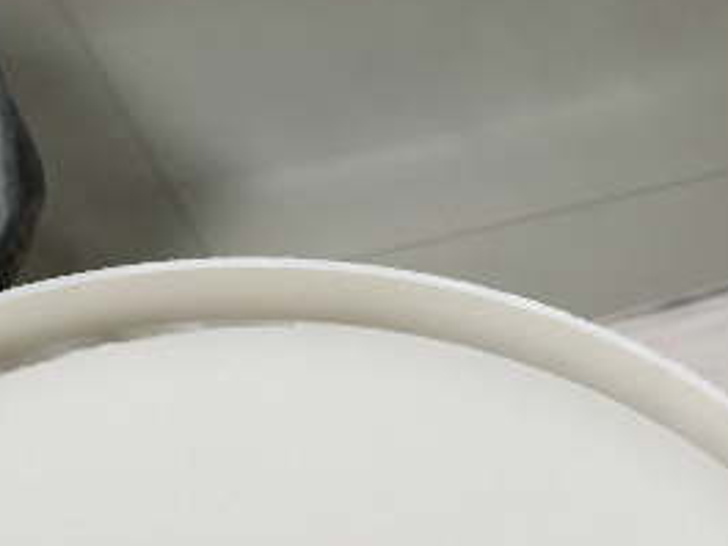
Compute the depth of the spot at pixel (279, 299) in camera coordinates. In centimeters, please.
11.6 cm
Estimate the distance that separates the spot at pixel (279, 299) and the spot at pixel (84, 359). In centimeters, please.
1.2 cm
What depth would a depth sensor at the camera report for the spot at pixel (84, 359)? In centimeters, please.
11.3 cm
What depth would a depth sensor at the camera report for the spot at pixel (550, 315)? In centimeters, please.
11.1 cm
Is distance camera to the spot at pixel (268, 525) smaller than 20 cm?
yes
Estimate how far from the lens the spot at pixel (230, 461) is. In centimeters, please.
10.6 cm
